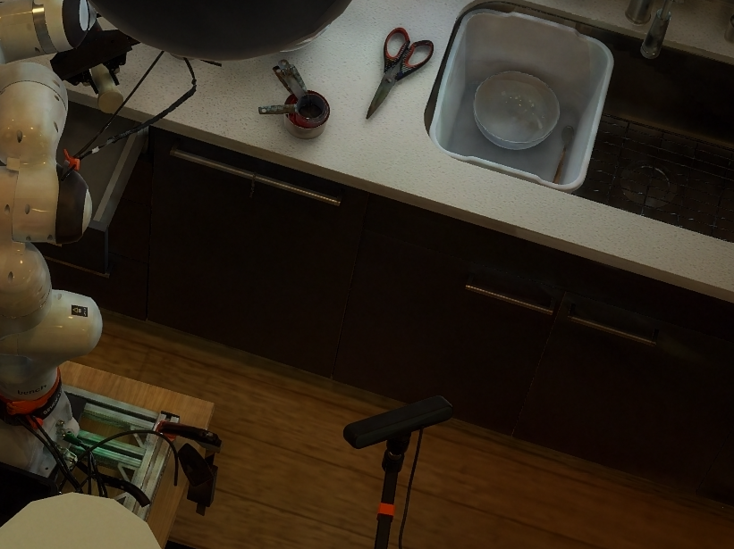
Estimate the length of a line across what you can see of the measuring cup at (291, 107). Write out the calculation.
Actual size ≈ 12.4 cm
Opposite edges: (258, 107), (324, 107)
Size in pixels = 324 - 258 = 66 px
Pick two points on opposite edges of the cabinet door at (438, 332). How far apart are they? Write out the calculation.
Actual size ≈ 39.8 cm
Opposite edges: (346, 304), (538, 363)
Size in pixels = sqrt((538 - 346)^2 + (363 - 304)^2) = 201 px
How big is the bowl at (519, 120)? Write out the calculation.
Actual size ≈ 16.7 cm
Opposite edges: (473, 110), (559, 110)
Size in pixels = 559 - 473 = 86 px
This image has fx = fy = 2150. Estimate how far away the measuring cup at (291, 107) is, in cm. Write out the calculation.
Distance = focal length * actual size / size in pixels = 2150 * 12.4 / 66 = 403.9 cm
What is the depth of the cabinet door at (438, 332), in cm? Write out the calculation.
Distance = focal length * actual size / size in pixels = 2150 * 39.8 / 201 = 425.7 cm
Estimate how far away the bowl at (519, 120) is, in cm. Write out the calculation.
Distance = focal length * actual size / size in pixels = 2150 * 16.7 / 86 = 417.5 cm
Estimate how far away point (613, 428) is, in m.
4.396
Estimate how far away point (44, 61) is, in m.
3.984
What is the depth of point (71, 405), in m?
3.752
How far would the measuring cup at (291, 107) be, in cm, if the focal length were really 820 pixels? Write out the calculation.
Distance = focal length * actual size / size in pixels = 820 * 12.4 / 66 = 154.1 cm
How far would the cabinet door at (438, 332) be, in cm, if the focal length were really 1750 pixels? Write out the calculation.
Distance = focal length * actual size / size in pixels = 1750 * 39.8 / 201 = 346.5 cm
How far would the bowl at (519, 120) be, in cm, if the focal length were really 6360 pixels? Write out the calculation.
Distance = focal length * actual size / size in pixels = 6360 * 16.7 / 86 = 1235.0 cm
